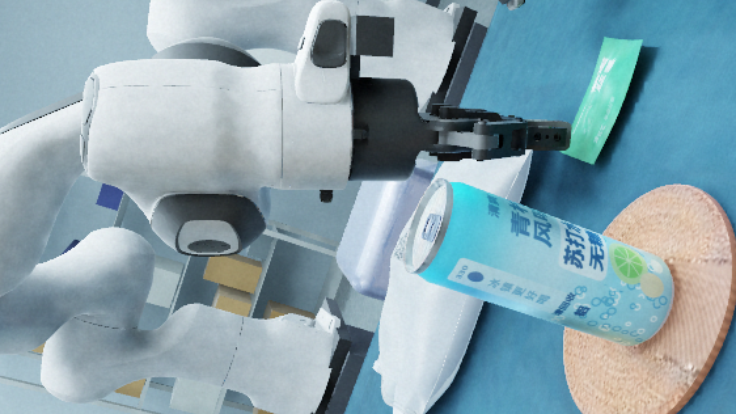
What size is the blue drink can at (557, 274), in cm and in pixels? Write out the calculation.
Physical size: about 15.1 cm
Edges: (412, 220), (667, 315)
Size in pixels = sqrt((667 - 412)^2 + (315 - 220)^2) = 272 px
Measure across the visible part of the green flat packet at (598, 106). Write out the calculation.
Physical size: about 9.7 cm
Edges: (578, 158), (625, 39)
Size in pixels = sqrt((625 - 578)^2 + (158 - 39)^2) = 128 px
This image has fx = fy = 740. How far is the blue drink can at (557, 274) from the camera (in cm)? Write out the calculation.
Distance from the camera = focal length * physical size / size in pixels = 740 * 15.1 / 272 = 41.1 cm
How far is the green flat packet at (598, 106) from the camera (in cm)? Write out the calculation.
Distance from the camera = focal length * physical size / size in pixels = 740 * 9.7 / 128 = 56.1 cm
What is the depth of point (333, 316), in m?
1.175
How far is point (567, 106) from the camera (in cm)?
64.8
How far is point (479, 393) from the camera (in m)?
0.633
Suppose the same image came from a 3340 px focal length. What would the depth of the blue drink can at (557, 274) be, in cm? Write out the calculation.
Distance from the camera = focal length * physical size / size in pixels = 3340 * 15.1 / 272 = 185.4 cm
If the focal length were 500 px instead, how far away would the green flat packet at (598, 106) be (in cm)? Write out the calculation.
Distance from the camera = focal length * physical size / size in pixels = 500 * 9.7 / 128 = 37.9 cm
